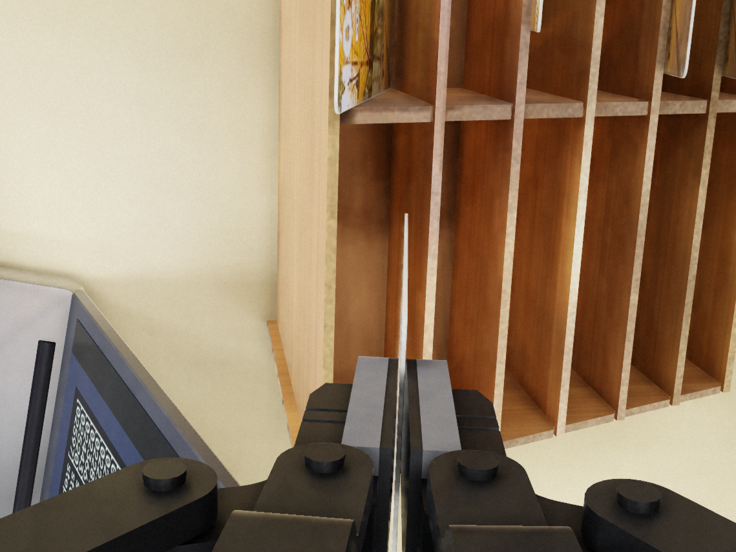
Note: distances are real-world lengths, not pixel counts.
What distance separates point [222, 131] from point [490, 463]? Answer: 10.3 in.
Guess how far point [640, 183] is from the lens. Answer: 11.0 in.
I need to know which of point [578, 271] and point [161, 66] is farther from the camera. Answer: Point [161, 66].
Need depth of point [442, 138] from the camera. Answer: 9.2 in.
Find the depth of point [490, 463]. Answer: 4.4 in.
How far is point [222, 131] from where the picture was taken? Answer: 13.9 in.
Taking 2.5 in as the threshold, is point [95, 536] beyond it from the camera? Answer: Yep.
